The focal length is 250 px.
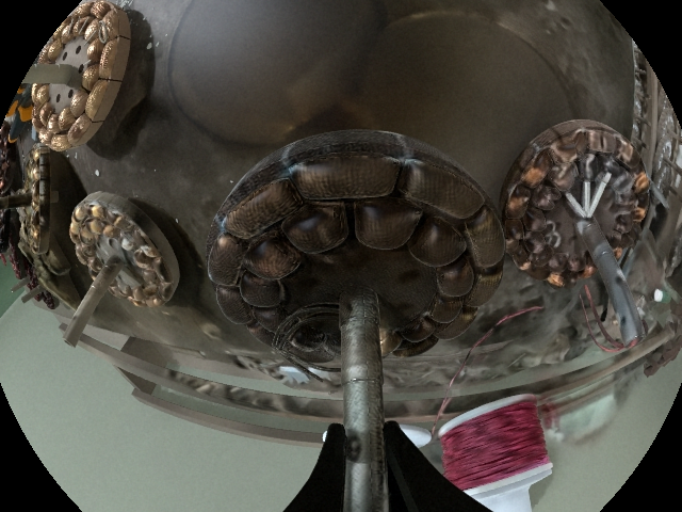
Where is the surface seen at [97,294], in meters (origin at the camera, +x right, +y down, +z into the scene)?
(-0.218, 0.035, 0.146)

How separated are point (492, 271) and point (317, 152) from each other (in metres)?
0.09

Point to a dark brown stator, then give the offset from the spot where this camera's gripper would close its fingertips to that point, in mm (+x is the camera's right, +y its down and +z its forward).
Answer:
(357, 254), offset (-2, -66, 19)

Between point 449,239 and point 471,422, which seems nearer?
point 449,239

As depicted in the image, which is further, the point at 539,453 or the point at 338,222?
the point at 539,453

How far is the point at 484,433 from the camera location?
186mm

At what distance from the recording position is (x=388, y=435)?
0.06m

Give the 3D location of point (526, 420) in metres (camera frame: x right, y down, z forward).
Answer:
(0.202, 0.179, 0.176)

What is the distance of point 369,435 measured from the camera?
66mm

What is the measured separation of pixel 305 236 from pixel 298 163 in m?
0.02

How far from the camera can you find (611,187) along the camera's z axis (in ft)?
0.32

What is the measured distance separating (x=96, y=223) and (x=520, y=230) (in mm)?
345

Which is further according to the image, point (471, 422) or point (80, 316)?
point (471, 422)

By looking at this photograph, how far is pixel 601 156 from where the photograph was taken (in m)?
0.09

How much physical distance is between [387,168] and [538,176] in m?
0.12

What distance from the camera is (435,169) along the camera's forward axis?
0.07 m

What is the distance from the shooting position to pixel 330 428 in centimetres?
7.1

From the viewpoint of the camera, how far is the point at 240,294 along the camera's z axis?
0.367ft
